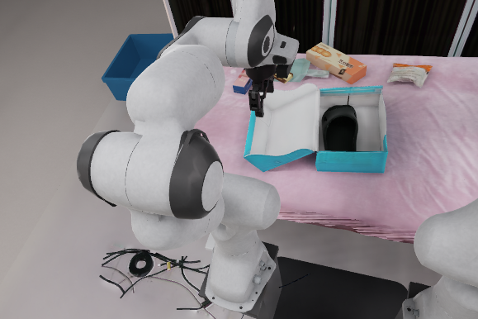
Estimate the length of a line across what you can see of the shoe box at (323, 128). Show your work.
Physical size ≈ 42.9 cm
Opposite edges: (248, 127), (386, 129)
Size in the image = √((386 − 248)² + (129 − 127)²) = 138 px
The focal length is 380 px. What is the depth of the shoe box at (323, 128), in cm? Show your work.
Depth = focal length × physical size ÷ size in the image = 380 × 42.9 ÷ 138 = 118.1 cm
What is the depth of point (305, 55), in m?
1.536
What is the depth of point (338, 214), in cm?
111.3
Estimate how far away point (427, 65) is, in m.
1.302
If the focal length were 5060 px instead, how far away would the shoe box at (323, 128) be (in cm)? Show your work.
Depth = focal length × physical size ÷ size in the image = 5060 × 42.9 ÷ 138 = 1573.0 cm
